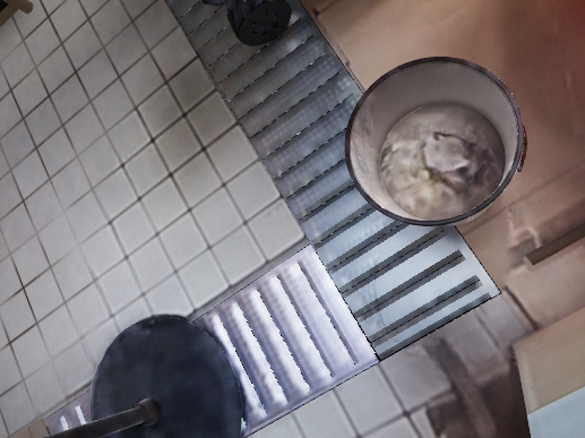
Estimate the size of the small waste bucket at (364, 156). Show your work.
Actual size ≈ 26.5 cm
Edges: (371, 205), (498, 78)
Apparent size = √((498 - 371)² + (205 - 78)²) = 180 px
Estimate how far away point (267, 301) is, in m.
1.229
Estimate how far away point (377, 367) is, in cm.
111.5
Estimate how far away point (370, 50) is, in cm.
120.8
